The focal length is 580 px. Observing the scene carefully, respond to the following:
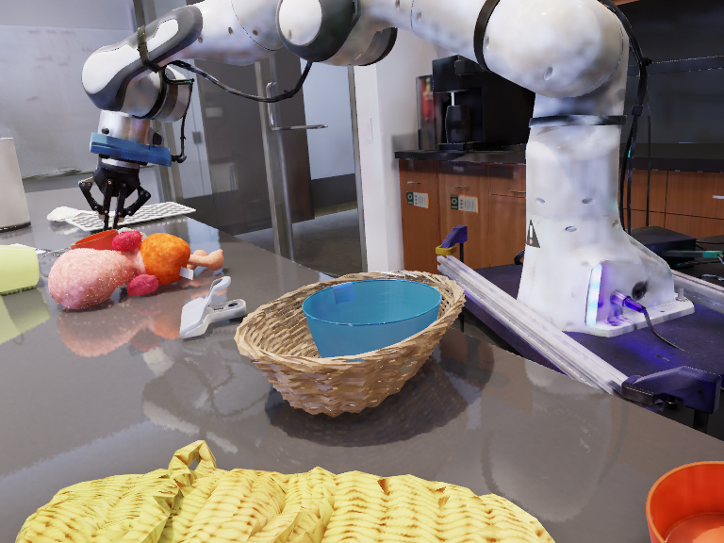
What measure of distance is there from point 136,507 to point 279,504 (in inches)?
2.58

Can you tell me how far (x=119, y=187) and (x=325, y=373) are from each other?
0.884 metres

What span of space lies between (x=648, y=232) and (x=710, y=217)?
3.596ft

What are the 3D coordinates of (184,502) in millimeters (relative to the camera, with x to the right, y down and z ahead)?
(-79, 103, 259)

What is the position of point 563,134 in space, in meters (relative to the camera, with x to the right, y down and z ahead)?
(0.241, -0.164, 0.692)

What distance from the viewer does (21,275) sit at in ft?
2.693

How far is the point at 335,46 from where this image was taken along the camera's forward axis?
2.489 ft

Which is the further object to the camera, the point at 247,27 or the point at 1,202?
the point at 1,202

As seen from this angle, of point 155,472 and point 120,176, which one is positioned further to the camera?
point 120,176

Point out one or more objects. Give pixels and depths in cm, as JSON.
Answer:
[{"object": "white clip", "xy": [204, 314], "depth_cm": 60.8}, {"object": "wicker basket", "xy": [311, 391], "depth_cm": 39.7}]

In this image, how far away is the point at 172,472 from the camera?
295 mm

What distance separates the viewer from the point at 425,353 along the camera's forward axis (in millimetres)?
447

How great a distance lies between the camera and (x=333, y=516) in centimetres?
27.9

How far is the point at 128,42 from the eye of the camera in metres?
0.901

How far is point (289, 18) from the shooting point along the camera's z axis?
74.4 centimetres

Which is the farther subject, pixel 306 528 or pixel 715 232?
pixel 715 232

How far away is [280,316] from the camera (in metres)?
0.504

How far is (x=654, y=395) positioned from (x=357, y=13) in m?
0.560
